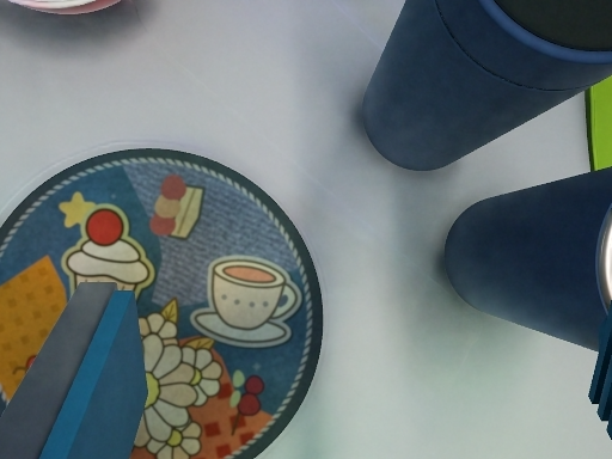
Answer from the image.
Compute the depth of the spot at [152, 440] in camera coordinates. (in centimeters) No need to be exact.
about 36 cm
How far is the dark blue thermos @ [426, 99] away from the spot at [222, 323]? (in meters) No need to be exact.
about 0.18 m
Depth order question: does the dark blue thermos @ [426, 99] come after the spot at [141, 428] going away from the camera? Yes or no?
no
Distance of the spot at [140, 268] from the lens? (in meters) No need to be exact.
about 0.37 m
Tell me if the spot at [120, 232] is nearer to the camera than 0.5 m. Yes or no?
yes
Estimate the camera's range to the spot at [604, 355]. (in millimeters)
about 111 mm
